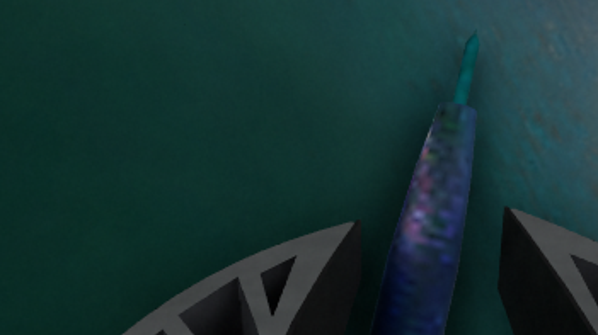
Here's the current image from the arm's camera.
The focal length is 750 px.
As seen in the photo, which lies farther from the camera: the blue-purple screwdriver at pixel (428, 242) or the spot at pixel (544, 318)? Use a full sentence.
Between the blue-purple screwdriver at pixel (428, 242) and the spot at pixel (544, 318), the more distant from the lens is the blue-purple screwdriver at pixel (428, 242).

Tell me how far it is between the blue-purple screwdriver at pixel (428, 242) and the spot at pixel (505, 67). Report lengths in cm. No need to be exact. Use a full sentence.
The distance separating the blue-purple screwdriver at pixel (428, 242) and the spot at pixel (505, 67) is roughly 4 cm.

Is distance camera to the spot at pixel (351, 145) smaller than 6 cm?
No

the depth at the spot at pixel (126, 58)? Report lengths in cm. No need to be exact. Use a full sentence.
The estimated depth of the spot at pixel (126, 58) from the camera is 14 cm.

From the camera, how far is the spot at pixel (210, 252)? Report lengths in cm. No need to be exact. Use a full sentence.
The distance from the camera to the spot at pixel (210, 252) comes out to 14 cm.

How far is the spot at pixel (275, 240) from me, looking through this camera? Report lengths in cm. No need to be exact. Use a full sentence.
The z-distance from the camera to the spot at pixel (275, 240) is 14 cm.

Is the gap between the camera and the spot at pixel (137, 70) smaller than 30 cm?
Yes

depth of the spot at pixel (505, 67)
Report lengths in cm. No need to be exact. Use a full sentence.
The spot at pixel (505, 67) is at a depth of 13 cm.

